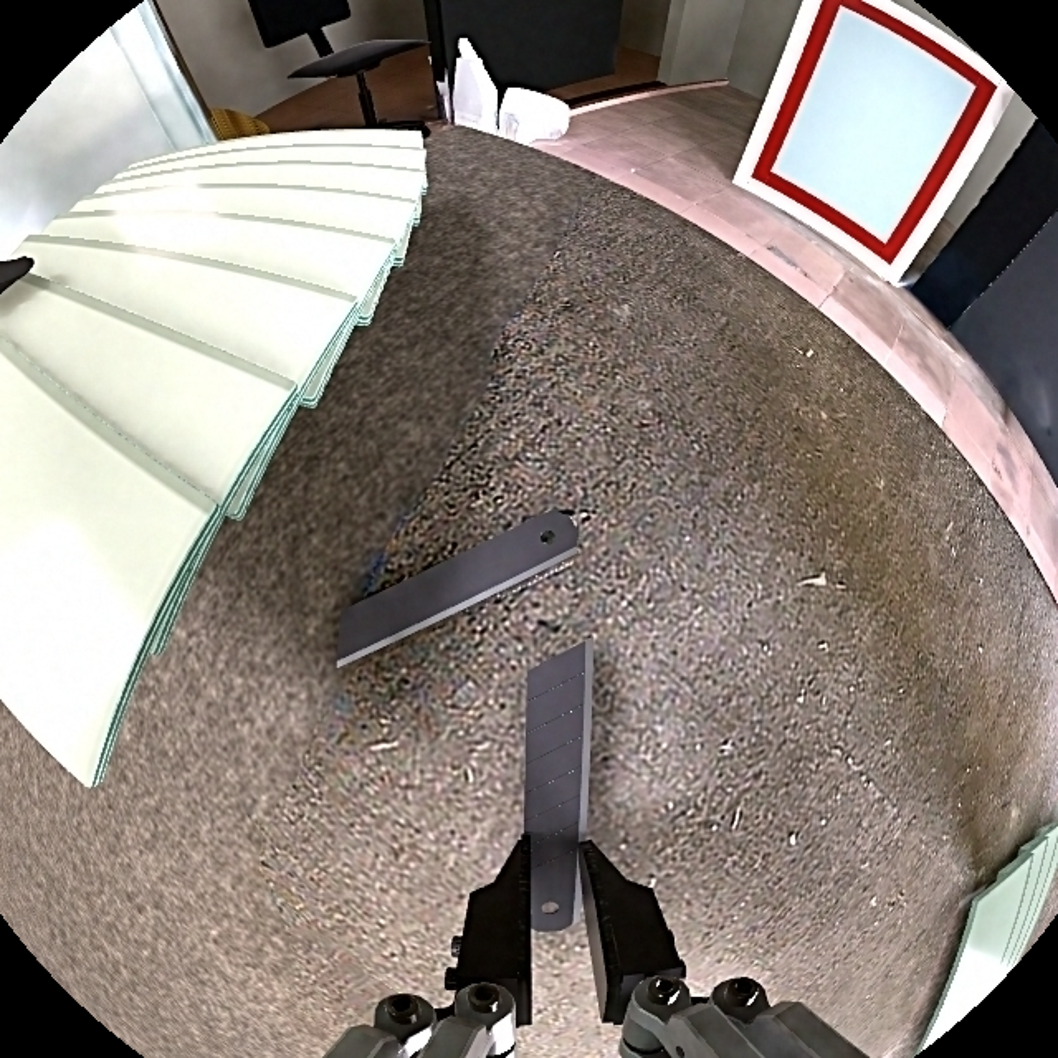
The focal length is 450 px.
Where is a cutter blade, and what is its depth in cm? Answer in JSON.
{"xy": [400, 599], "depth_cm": 15.0}
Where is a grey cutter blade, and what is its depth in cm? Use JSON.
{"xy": [564, 807], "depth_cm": 11.0}
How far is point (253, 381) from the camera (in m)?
0.081
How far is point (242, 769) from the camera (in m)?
0.133
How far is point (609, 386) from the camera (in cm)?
17.8
